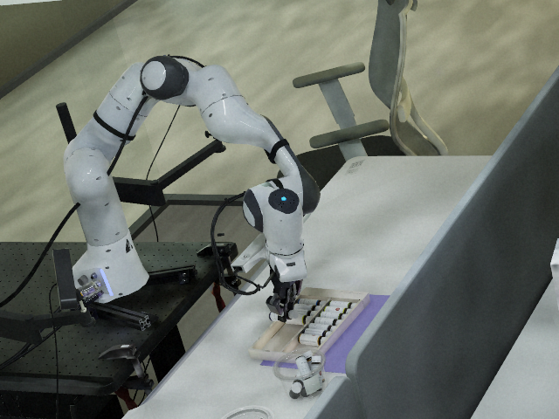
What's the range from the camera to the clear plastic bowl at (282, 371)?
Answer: Looks like 3.52 metres.
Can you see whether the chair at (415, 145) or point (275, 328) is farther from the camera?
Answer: Probably the chair at (415, 145).
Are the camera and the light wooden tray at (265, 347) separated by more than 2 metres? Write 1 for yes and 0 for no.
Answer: 1
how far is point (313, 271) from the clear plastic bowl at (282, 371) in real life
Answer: Estimated: 0.53 metres.
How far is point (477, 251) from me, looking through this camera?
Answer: Depth: 3.30 metres.
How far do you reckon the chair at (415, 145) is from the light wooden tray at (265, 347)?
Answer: Just about 1.56 metres.
